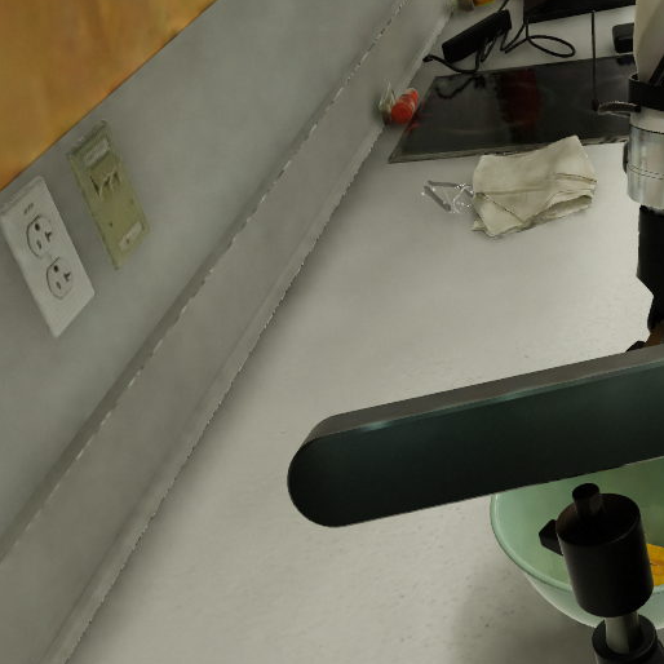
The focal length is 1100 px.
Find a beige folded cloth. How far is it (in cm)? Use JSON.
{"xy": [549, 184], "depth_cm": 131.5}
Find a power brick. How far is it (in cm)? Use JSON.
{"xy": [500, 26], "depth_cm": 184.5}
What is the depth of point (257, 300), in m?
1.21
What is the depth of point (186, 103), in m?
1.11
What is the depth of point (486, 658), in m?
0.77
